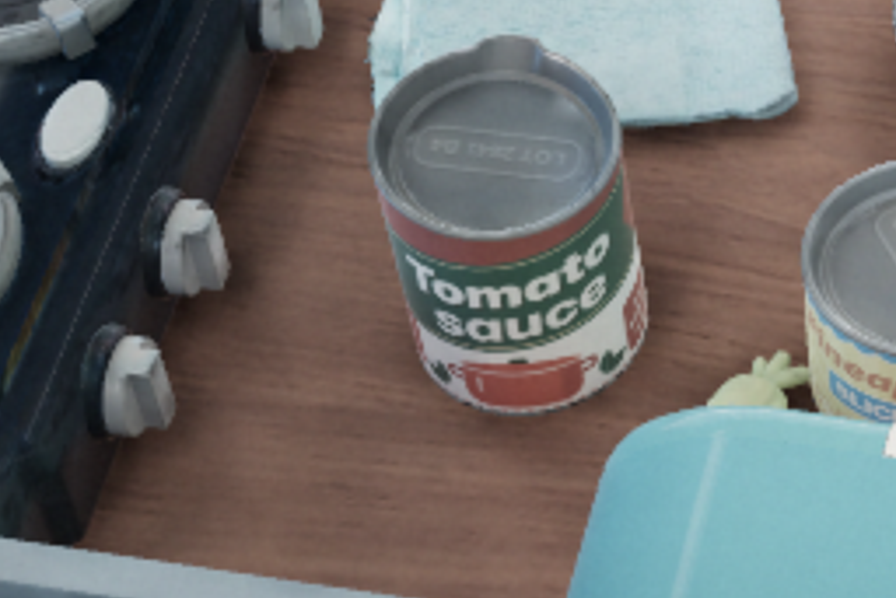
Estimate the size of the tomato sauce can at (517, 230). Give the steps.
Physical span ≈ 10.4 cm
Edge pixels: (468, 45), (564, 408)
Apparent span = sqrt((564 - 468)^2 + (408 - 45)^2) = 375 px
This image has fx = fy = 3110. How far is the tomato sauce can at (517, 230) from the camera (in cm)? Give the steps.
Distance = focal length * physical span / apparent span = 3110 * 10.4 / 375 = 86.3 cm
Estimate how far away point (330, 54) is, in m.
0.94
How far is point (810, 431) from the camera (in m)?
0.67
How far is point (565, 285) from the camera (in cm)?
81.9
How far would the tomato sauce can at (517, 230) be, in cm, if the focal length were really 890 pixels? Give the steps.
Distance = focal length * physical span / apparent span = 890 * 10.4 / 375 = 24.7 cm
